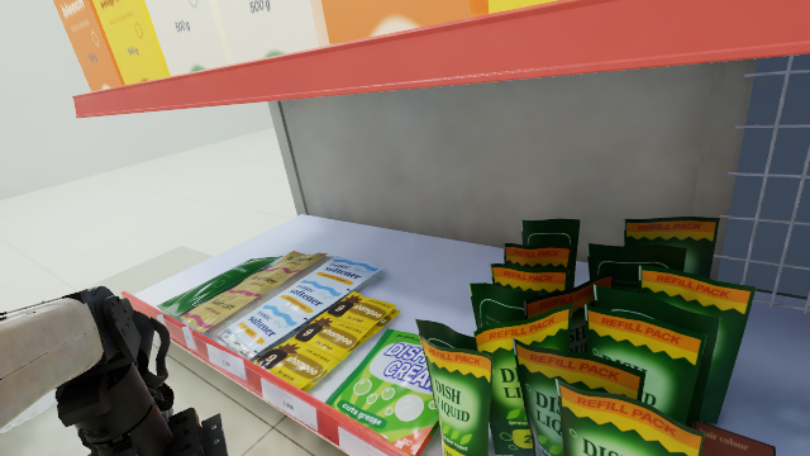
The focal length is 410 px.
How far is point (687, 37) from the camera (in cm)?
18.8
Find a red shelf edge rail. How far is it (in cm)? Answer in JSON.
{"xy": [324, 419], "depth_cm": 45.8}
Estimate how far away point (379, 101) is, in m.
0.826
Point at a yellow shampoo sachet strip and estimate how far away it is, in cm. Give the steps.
Position in the image: (338, 342)
Endpoints: (279, 377), (385, 302)
Span in pixels = √((385 - 279)² + (377 - 302)²) = 130 px
True span ≈ 18.8 cm
Depth = focal length · true span / span in pixels = 410 · 18.8 / 130 = 59.3 cm
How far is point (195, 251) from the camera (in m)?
1.275
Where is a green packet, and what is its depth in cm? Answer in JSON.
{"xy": [218, 286], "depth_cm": 74.7}
